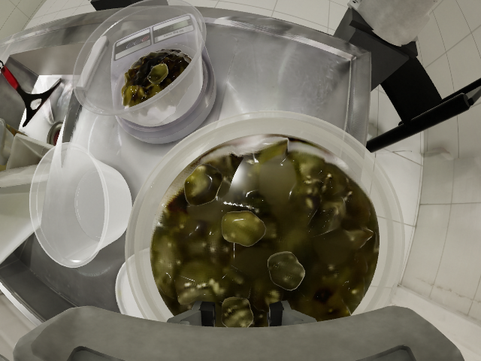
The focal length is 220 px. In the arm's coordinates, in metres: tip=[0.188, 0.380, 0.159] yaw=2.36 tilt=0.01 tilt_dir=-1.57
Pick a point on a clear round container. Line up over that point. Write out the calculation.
Clear round container: at (104, 53)
Spot straight below the gripper: (241, 258)
Gap right in the image ≈ -0.173 m
Gap up in the image ≈ 0.262 m
Image right, in the arm's axes = (cos(yaw), sin(yaw)) = (cos(2.36), sin(2.36)) = (-0.710, 0.704)
Image up, in the arm's axes = (-sin(yaw), cos(yaw)) = (-0.704, -0.710)
Move = gap right · image right + gap up · image up = -0.173 · (-0.710, 0.704) + 0.262 · (-0.704, -0.710) = (-0.062, -0.308) m
Target = tip + move = (0.188, 0.380) + (-0.062, -0.308) = (0.126, 0.072) m
Length of the move = √((-0.062)² + (-0.308)²) = 0.314 m
Already lined up (within 0.02 m)? 0.314 ≥ 0.02, so no
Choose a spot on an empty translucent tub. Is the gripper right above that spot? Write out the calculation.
Empty translucent tub: at (65, 206)
Spot straight below the gripper: (241, 258)
Gap right in the image ≈ -0.289 m
Gap up in the image ≈ 0.064 m
Image right, in the arm's axes = (cos(yaw), sin(yaw)) = (cos(2.36), sin(2.36)) = (-0.710, 0.704)
Image up, in the arm's axes = (-sin(yaw), cos(yaw)) = (-0.704, -0.710)
Move = gap right · image right + gap up · image up = -0.289 · (-0.710, 0.704) + 0.064 · (-0.704, -0.710) = (0.160, -0.249) m
Target = tip + move = (0.188, 0.380) + (0.160, -0.249) = (0.348, 0.131) m
Length of the move = √(0.160² + (-0.249)²) = 0.296 m
Lined up (within 0.02 m)? 0.296 ≥ 0.02, so no
